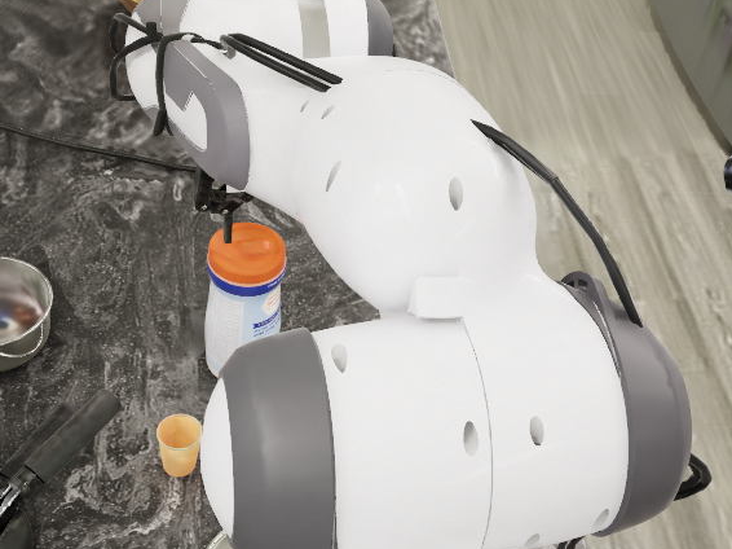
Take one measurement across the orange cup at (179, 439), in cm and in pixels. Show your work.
Actual size ≈ 6.0 cm
Edges: (179, 414), (179, 476)
Apparent size = 476 - 414 = 62 px
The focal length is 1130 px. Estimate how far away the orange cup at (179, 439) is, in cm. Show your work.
Distance from the camera = focal length * actual size / apparent size = 1130 * 6.0 / 62 = 109.4 cm
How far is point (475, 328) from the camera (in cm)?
48.7
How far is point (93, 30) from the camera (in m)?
1.550
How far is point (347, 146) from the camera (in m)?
0.515
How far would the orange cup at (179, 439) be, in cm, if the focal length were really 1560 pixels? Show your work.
Distance from the camera = focal length * actual size / apparent size = 1560 * 6.0 / 62 = 151.0 cm
